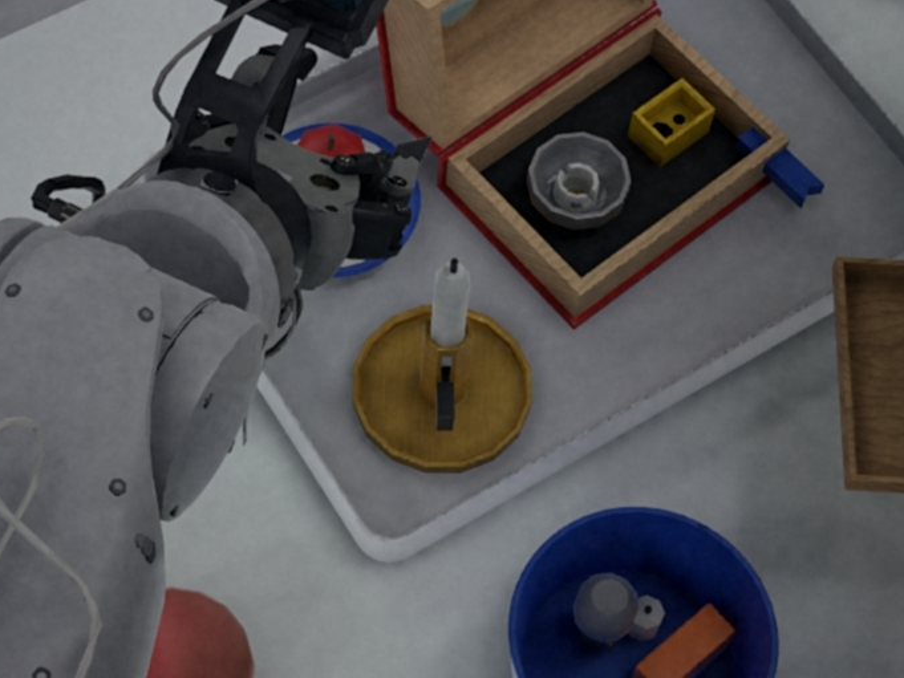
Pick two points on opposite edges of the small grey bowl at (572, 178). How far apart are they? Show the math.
Physical size ≈ 5.5 cm
Edge pixels: (531, 165), (626, 196)
Size in the image = √((626 − 531)² + (196 − 165)²) = 100 px
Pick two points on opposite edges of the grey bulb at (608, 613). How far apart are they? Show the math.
Physical size ≈ 2.9 cm
Edge pixels: (575, 599), (632, 623)
Size in the image = √((632 − 575)² + (623 − 599)²) = 62 px
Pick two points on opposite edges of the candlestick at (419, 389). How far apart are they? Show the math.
Physical size ≈ 9.4 cm
Edge pixels: (353, 389), (532, 389)
Size in the image = 532 − 353 = 179 px
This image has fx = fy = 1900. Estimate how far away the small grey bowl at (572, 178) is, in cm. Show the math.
Distance from the camera = focal length × physical size / size in the image = 1900 × 5.5 / 100 = 104.5 cm
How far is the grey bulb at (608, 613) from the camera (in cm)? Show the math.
Distance from the camera = focal length × physical size / size in the image = 1900 × 2.9 / 62 = 88.9 cm
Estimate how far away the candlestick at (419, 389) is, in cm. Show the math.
Distance from the camera = focal length × physical size / size in the image = 1900 × 9.4 / 179 = 99.8 cm
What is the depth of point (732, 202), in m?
1.061
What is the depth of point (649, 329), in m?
1.028
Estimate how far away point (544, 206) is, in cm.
102.8
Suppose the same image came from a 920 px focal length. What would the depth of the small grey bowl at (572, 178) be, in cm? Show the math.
Distance from the camera = focal length × physical size / size in the image = 920 × 5.5 / 100 = 50.6 cm
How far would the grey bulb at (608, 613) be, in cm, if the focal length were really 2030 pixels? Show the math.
Distance from the camera = focal length × physical size / size in the image = 2030 × 2.9 / 62 = 95.0 cm
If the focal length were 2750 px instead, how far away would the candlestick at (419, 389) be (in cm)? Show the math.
Distance from the camera = focal length × physical size / size in the image = 2750 × 9.4 / 179 = 144.4 cm
